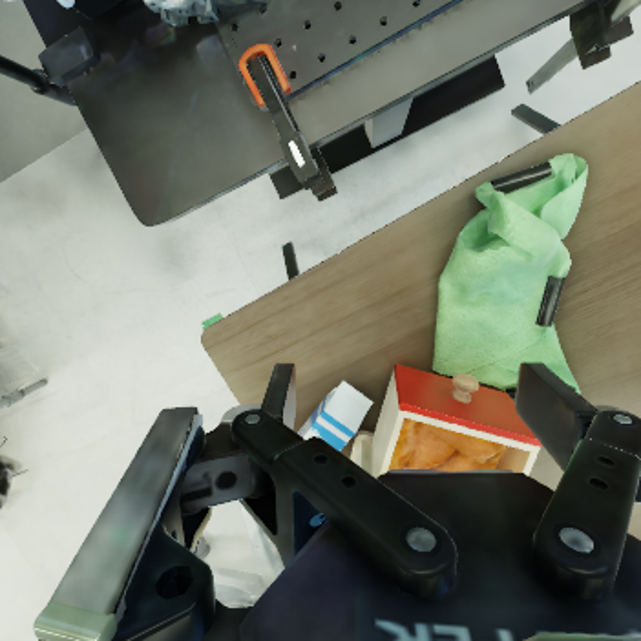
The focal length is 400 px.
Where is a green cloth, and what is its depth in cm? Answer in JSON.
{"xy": [506, 280], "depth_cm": 34.6}
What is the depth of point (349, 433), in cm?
39.3
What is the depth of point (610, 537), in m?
0.07
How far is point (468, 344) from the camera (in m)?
0.39
